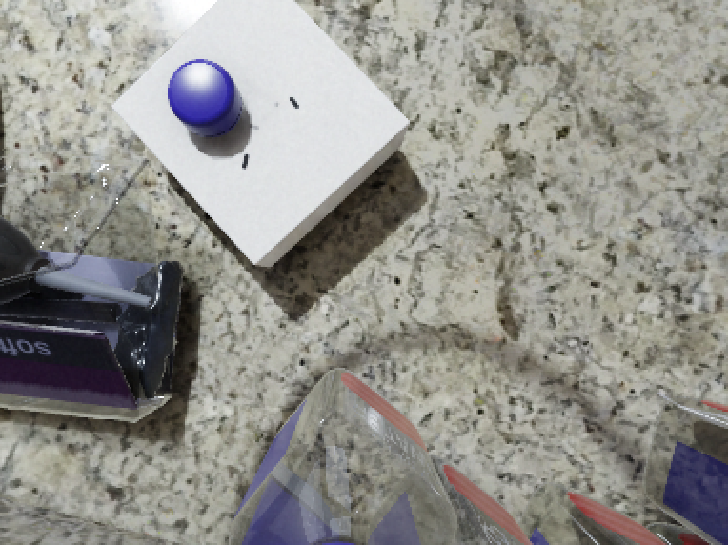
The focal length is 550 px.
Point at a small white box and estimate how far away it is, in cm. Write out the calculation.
Position in the image: (292, 130)
Opposite edges: (182, 36), (340, 201)
Span in pixels = sqrt((340 - 182)^2 + (201 - 36)^2) = 228 px
Real span ≈ 10.7 cm
Depth = focal length * real span / span in pixels = 550 * 10.7 / 228 = 25.8 cm
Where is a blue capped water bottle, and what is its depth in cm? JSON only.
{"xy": [343, 456], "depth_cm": 16.5}
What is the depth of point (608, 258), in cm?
30.1
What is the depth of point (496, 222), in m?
0.30
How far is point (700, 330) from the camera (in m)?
0.30
